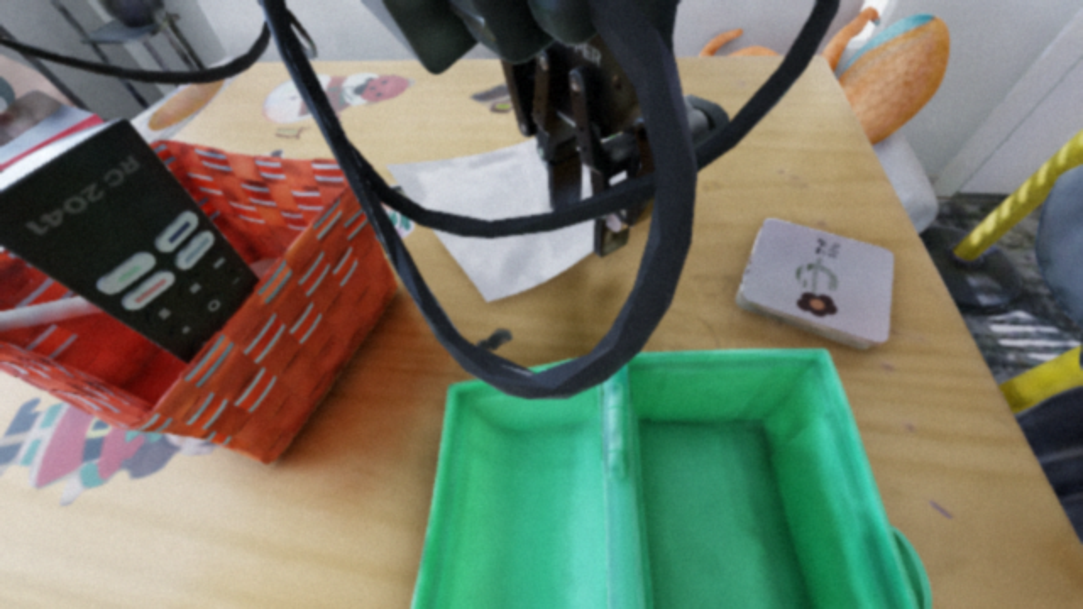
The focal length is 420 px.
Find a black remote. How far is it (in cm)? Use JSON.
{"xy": [117, 229], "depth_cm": 11.0}
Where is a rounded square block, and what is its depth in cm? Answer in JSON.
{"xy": [791, 288], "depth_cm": 22.9}
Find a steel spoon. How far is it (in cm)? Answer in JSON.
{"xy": [61, 312], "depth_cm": 17.9}
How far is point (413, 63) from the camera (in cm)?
44.9
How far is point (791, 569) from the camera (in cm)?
16.5
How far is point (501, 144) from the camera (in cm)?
35.2
